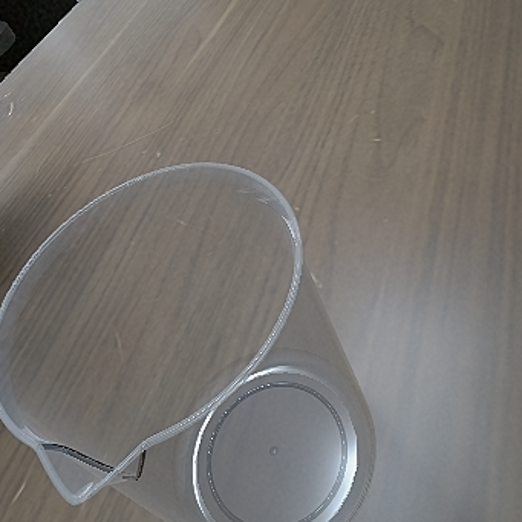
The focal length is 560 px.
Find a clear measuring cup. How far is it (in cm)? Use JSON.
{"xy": [155, 381], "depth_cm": 18.4}
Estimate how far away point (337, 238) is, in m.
0.238
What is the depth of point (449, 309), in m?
0.196
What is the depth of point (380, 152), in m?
0.264
